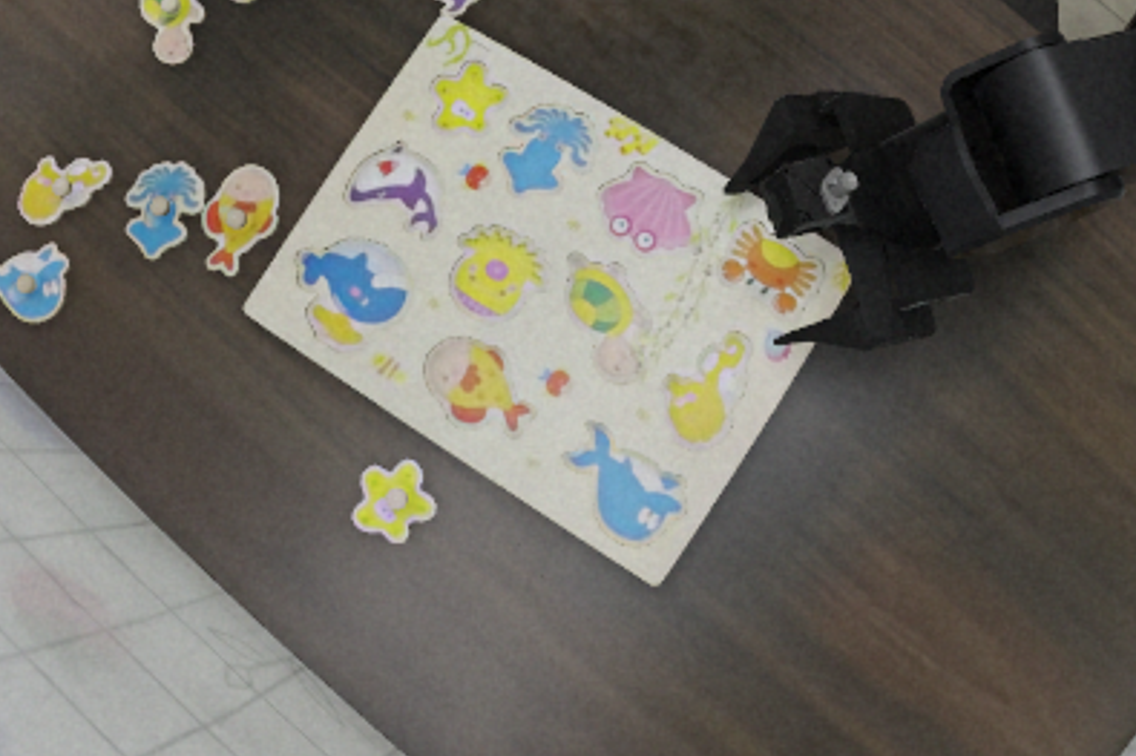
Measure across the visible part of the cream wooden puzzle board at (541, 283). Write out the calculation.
Actual span: about 29.6 cm
Edges: (345, 155), (761, 427)
Apparent span = sqrt((761 - 345)^2 + (427 - 155)^2) = 497 px
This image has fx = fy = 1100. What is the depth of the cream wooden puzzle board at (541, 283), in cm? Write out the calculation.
Distance from the camera = focal length * actual span / apparent span = 1100 * 29.6 / 497 = 65.5 cm
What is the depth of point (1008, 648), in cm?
59.2
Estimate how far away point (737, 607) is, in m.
0.614
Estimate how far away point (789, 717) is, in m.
0.606
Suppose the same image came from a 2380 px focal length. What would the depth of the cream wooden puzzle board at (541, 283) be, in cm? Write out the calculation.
Distance from the camera = focal length * actual span / apparent span = 2380 * 29.6 / 497 = 141.7 cm
